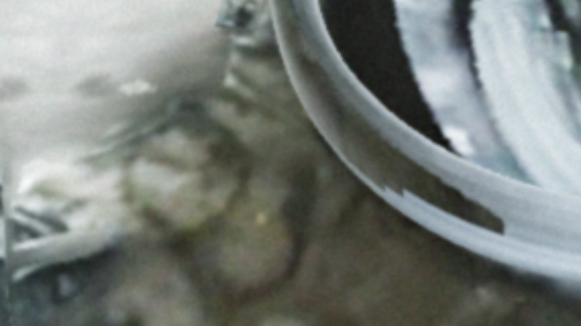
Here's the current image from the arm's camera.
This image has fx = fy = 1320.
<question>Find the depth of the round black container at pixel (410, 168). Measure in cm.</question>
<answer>About 38.1 cm.</answer>
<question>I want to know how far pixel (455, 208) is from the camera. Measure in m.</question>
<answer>Maybe 0.377 m.</answer>
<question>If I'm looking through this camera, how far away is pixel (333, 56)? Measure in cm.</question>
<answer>40.7 cm or so.</answer>
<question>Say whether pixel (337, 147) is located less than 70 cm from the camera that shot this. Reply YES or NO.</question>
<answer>YES</answer>
